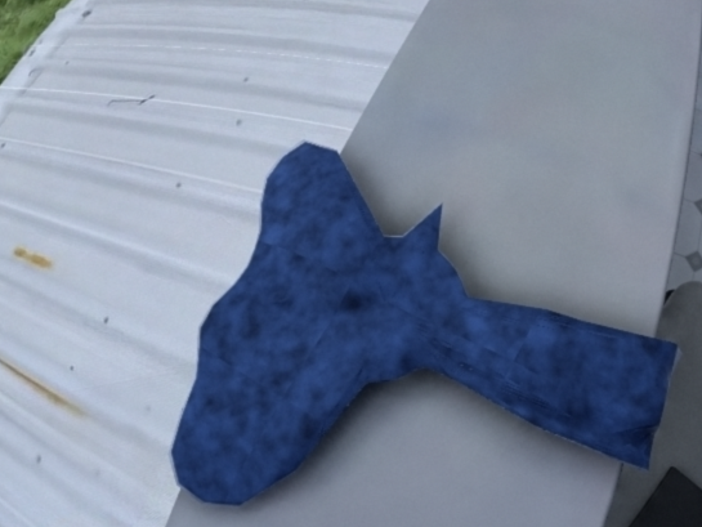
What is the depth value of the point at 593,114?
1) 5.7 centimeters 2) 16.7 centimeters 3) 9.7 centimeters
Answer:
2
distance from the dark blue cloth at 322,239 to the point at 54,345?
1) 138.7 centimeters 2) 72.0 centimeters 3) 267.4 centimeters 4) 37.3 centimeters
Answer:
1
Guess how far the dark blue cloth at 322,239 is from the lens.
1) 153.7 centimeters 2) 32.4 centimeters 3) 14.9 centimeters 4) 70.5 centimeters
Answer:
3
